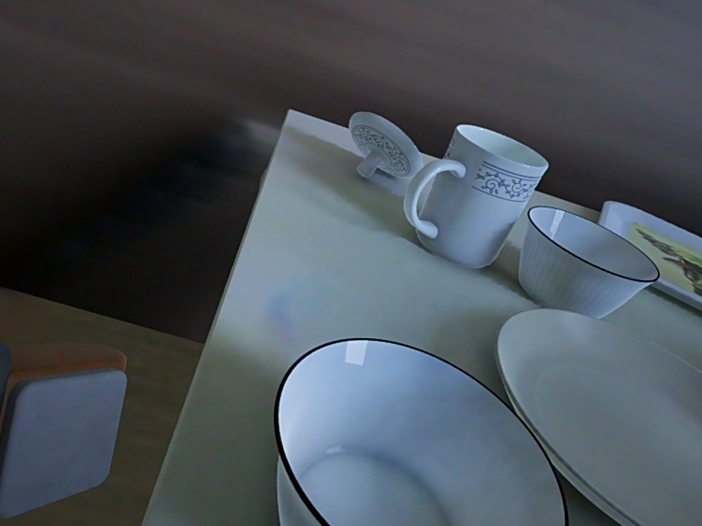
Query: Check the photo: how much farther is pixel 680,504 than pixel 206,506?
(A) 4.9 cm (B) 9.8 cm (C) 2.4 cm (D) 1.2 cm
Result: (B) 9.8 cm
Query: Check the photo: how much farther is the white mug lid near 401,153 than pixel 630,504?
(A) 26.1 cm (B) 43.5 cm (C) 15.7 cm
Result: (A) 26.1 cm
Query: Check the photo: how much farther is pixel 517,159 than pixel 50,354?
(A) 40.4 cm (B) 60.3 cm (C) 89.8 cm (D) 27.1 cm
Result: (A) 40.4 cm
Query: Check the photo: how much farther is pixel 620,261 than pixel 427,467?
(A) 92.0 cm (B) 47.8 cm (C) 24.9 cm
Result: (C) 24.9 cm
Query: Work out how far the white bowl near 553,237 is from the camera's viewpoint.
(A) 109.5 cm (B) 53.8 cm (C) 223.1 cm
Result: (B) 53.8 cm
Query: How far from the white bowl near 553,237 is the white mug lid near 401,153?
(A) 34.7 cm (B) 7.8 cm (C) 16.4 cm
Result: (C) 16.4 cm
